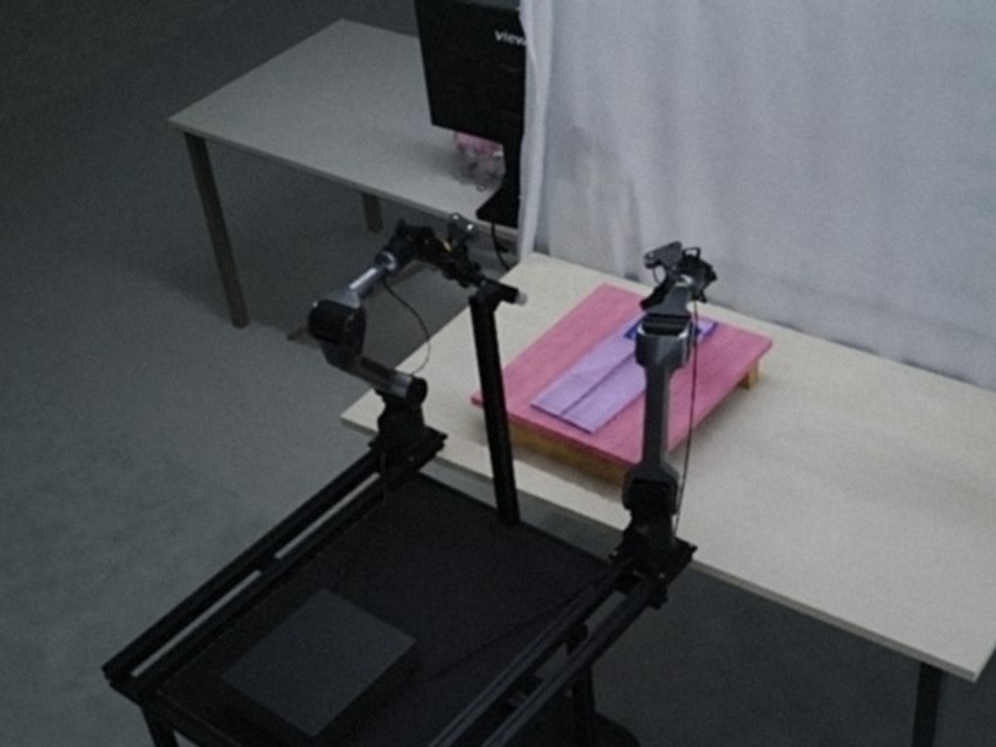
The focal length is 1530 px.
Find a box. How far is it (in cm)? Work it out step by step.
Pixel: (329, 696)
Opposite edges: (261, 727), (377, 617)
Size in the image = √((377 − 261)² + (727 − 617)²) = 160 px
Real size ≈ 27.1 cm
Distance = focal length × real size / size in the image = 1530 × 27.1 / 160 = 259.1 cm
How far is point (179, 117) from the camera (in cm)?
442.2
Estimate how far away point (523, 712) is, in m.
2.534
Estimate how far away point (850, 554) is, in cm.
277.0
